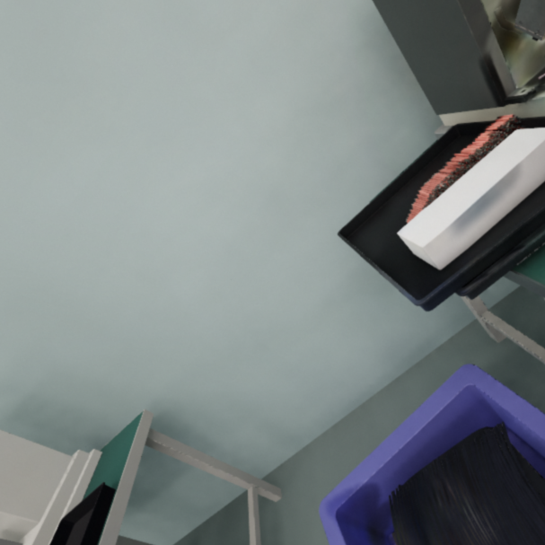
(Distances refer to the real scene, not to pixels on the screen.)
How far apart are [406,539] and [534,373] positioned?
0.646m

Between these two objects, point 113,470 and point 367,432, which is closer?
point 113,470

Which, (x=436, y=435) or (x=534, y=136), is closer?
(x=534, y=136)

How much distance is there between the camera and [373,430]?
115.0 centimetres

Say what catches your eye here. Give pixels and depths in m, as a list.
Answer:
- long white block (522, 166): 0.375 m

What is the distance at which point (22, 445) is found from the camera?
0.924 meters

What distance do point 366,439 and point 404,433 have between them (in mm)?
413

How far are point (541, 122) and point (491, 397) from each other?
0.626 metres

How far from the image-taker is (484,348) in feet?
3.407

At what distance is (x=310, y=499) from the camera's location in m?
1.160

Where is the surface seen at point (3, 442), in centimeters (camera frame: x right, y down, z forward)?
(-83.3, 52.4, 89.5)

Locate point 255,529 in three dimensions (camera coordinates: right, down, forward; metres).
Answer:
(-0.061, 0.949, 1.057)

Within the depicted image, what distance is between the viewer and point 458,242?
0.407m

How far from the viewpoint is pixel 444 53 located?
0.519 metres

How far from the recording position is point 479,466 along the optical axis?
0.647 meters

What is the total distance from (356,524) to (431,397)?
43.7cm

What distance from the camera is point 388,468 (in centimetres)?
79.6

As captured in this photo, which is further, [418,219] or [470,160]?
[470,160]
